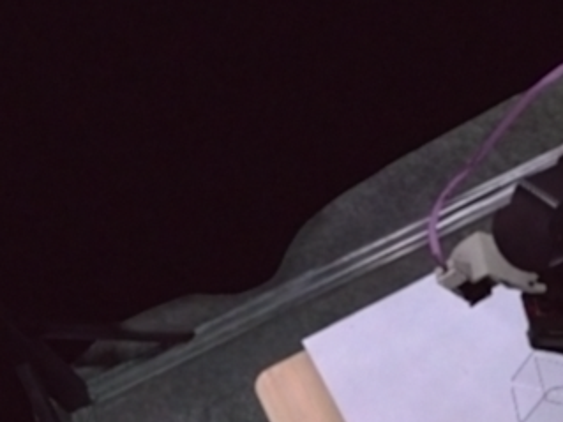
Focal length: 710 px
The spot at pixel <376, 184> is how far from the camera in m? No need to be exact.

2.1

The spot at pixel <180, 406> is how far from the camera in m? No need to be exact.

1.8

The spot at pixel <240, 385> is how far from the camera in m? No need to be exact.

1.8

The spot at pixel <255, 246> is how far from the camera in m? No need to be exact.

1.9

